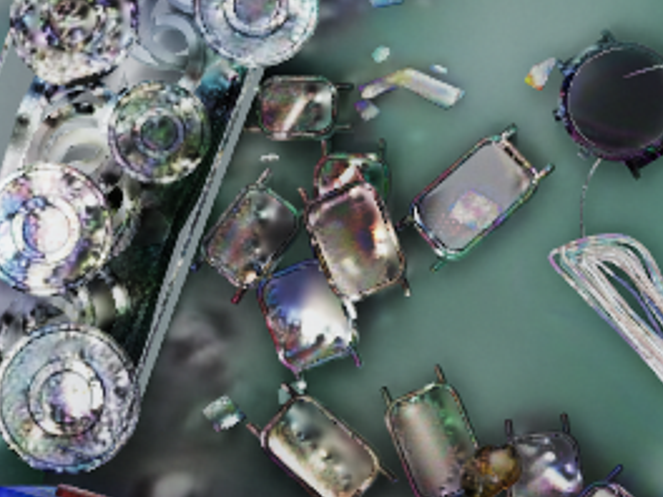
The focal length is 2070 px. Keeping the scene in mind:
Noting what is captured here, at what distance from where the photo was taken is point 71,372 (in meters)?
0.768

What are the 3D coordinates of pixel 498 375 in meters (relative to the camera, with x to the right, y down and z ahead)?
(0.063, 0.048, 0.786)

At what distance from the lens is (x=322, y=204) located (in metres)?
0.787

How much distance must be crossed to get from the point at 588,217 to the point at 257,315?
0.132 m

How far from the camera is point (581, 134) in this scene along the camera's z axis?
2.561ft

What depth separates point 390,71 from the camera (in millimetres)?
804

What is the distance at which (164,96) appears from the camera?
773 millimetres

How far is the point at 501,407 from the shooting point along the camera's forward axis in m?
0.785

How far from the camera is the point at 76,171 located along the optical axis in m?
0.773

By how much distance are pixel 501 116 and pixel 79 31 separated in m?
0.165

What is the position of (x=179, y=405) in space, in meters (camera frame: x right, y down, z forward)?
(-0.059, 0.061, 0.800)

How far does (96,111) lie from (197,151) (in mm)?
44

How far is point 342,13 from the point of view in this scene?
0.809m

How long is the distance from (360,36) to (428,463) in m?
0.167
